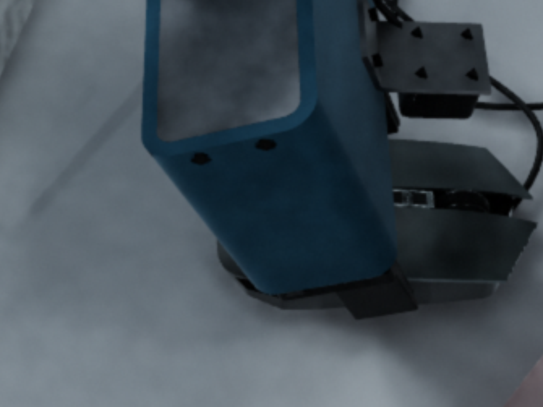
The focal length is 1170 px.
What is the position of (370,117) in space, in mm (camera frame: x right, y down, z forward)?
(29, -25, 349)

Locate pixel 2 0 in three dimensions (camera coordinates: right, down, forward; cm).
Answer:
(-11.9, -8.9, 51.4)

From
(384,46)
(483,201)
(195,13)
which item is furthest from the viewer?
(483,201)

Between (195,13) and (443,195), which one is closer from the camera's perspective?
(195,13)

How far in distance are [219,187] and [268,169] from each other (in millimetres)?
15

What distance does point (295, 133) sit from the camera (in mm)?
285

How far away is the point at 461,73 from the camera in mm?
371

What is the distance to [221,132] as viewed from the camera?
11.39 inches

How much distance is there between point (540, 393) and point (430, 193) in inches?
4.46

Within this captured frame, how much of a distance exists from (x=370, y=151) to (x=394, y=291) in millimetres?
92

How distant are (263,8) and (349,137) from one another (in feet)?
0.13

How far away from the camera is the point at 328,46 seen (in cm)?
30.9

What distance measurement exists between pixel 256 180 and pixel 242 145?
0.055 ft

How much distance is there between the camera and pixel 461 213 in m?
0.44

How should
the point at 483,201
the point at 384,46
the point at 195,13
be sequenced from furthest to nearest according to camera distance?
the point at 483,201
the point at 384,46
the point at 195,13

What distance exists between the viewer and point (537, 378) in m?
0.35

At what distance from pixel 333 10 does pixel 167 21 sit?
46 millimetres

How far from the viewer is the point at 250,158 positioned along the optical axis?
293 millimetres

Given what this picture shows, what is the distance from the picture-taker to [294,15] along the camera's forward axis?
0.30m

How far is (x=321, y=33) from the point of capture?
30.4cm

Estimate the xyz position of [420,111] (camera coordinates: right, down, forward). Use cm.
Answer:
(4.8, -3.0, 38.0)
